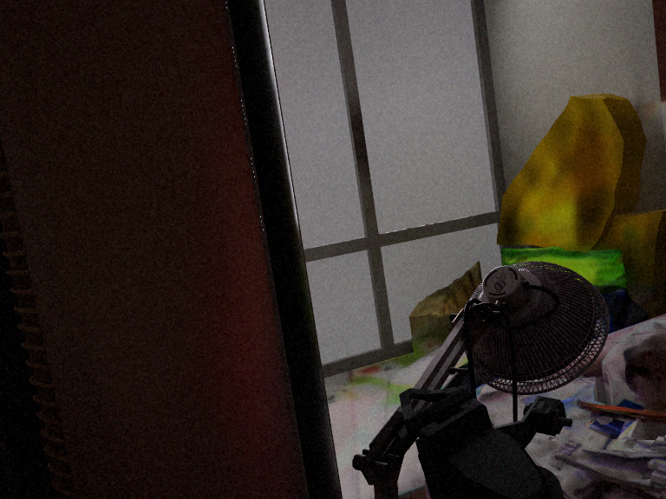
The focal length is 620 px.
### distance from the black power cord located at (510,333) to the small blue packet located at (613,433)?
[A] 31.6 inches
[B] 10.6 inches
[C] 18.3 inches
[D] 6.1 inches
[C]

### Let me check the distance from the spot at pixel (131,230) to the spot at pixel (142,113).
[A] 5.0 inches
[B] 8.9 inches
[A]

### which is deeper the small blue packet located at (613,433) or the spot at pixel (131,230)
[A] the spot at pixel (131,230)
[B] the small blue packet located at (613,433)
[B]

